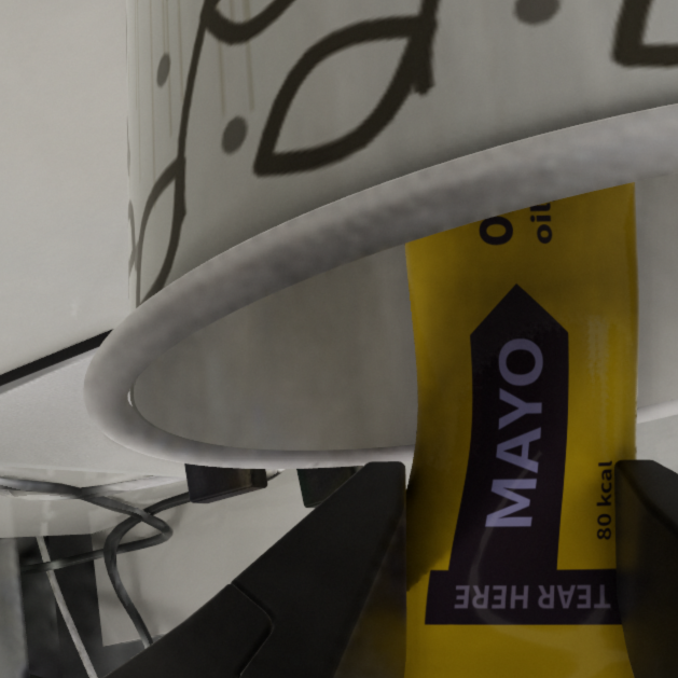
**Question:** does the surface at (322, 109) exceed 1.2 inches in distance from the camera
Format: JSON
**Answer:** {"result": true}

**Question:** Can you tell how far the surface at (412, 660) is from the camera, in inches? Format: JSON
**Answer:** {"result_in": 4}

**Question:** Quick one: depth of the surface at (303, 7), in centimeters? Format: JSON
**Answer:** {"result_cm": 7}

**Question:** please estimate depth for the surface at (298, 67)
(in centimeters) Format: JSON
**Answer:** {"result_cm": 7}

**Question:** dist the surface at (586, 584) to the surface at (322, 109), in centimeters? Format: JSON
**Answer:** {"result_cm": 6}

